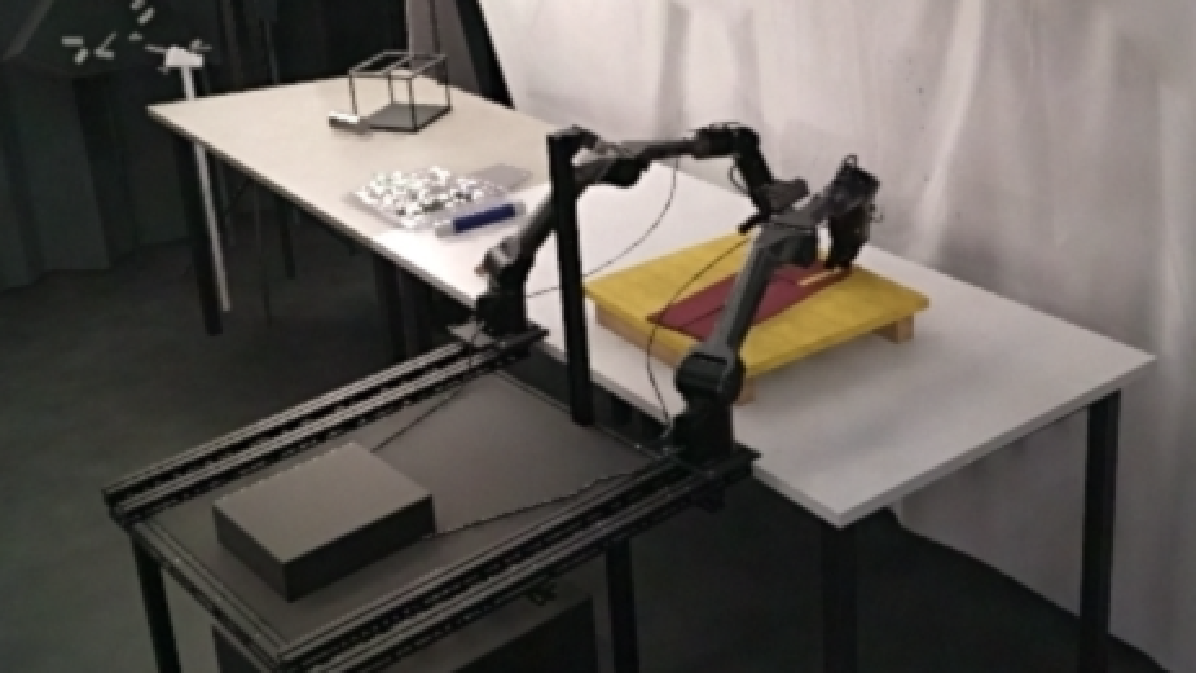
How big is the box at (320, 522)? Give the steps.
True size ≈ 29.0 cm
Edges: (237, 558), (416, 482)
Size in pixels = √((416 − 237)² + (558 − 482)²) = 194 px
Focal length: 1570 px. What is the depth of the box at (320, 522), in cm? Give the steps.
Depth = focal length × true size ÷ size in pixels = 1570 × 29.0 ÷ 194 = 234.7 cm
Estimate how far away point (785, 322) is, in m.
2.773
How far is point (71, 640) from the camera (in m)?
3.468
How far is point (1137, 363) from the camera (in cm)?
269.9
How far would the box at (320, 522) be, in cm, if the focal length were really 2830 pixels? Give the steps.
Depth = focal length × true size ÷ size in pixels = 2830 × 29.0 ÷ 194 = 423.0 cm
